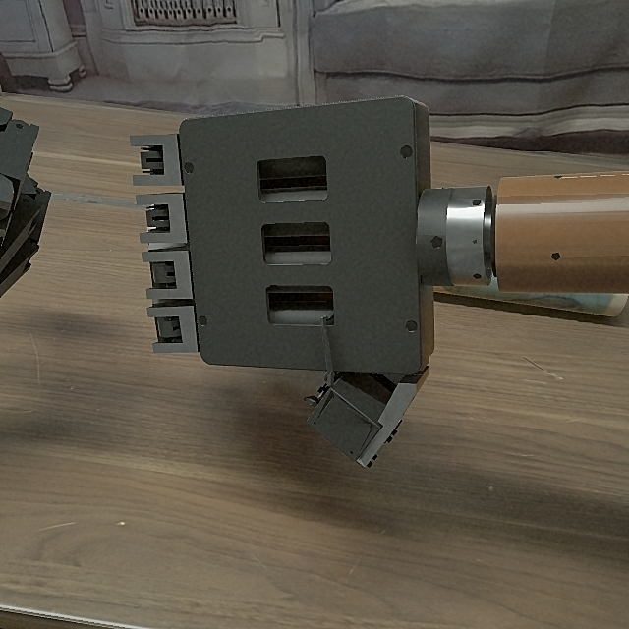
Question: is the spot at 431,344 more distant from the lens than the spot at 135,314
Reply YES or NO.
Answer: NO

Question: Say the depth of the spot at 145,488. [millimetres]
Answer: approx. 449 mm

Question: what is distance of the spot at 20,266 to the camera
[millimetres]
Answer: approx. 424 mm

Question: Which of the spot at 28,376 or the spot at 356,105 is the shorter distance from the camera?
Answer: the spot at 356,105

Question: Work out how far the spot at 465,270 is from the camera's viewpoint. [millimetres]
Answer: approx. 286 mm

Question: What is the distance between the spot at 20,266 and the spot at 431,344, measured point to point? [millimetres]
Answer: approx. 270 mm

